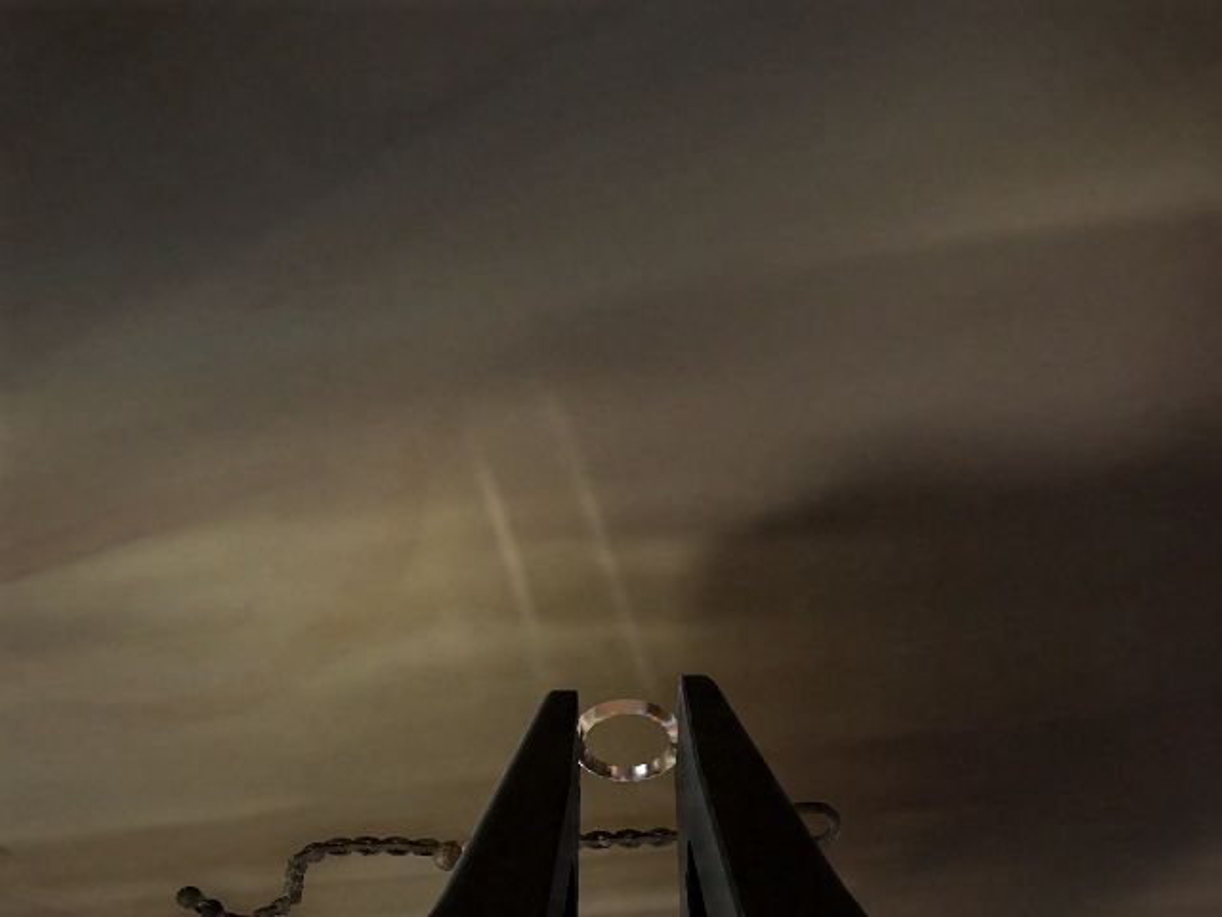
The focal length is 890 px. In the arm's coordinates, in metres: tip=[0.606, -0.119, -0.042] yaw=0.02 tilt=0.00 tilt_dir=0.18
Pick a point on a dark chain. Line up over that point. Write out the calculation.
Dark chain: at (449, 853)
Spot straight below the gripper: (622, 537)
Gap right in the image ~ -0.029 m
Gap up in the image ~ -0.064 m
Image right, in the arm's axes = (cos(yaw), sin(yaw)) = (cos(0.02), sin(0.02)) = (1.000, 0.020)
Image up, in the arm's axes = (-sin(yaw), cos(yaw)) = (-0.020, 1.000)
Move = gap right * image right + gap up * image up = -0.029 * (1.000, 0.020) + (-0.064) * (-0.020, 1.000) = (-0.028, -0.065) m
Goal = tip + move = (0.606, -0.119) + (-0.028, -0.065) = (0.578, -0.184) m
Distance to move = sqrt((-0.028)**2 + (-0.065)**2) = 0.071 m
Lined up before moving (within 0.02 m)? 0.071 >= 0.02, so no
